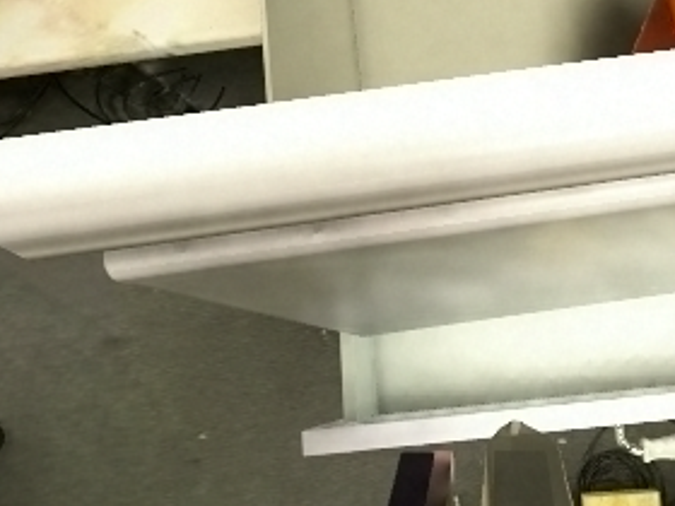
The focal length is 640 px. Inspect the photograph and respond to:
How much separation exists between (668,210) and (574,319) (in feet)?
1.442

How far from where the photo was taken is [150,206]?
11.5 centimetres

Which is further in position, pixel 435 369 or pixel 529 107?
pixel 435 369

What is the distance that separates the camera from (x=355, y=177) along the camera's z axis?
0.107 meters

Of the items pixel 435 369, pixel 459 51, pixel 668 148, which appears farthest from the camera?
pixel 435 369

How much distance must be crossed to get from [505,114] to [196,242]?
2.98 inches

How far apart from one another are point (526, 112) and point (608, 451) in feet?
4.208

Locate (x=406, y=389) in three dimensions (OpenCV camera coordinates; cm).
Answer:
(6.5, 12.1, 57.4)

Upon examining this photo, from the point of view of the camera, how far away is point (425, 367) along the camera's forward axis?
22.55 inches

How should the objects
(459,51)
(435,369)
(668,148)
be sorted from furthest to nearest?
1. (435,369)
2. (459,51)
3. (668,148)

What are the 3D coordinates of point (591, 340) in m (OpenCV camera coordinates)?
(0.227, 0.080, 0.538)

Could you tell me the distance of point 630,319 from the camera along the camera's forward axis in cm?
53.3

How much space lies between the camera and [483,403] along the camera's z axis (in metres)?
0.554

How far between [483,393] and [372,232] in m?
0.452

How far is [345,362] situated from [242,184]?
0.412m

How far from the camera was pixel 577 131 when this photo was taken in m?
0.098

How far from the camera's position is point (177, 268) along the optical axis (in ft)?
0.497

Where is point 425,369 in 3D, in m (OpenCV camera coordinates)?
(0.082, 0.105, 0.572)

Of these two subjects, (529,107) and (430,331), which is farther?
(430,331)

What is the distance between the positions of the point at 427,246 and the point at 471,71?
290 mm

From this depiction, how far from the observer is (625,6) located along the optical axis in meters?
0.388

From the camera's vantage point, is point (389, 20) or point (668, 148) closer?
point (668, 148)

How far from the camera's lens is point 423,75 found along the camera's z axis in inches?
16.30
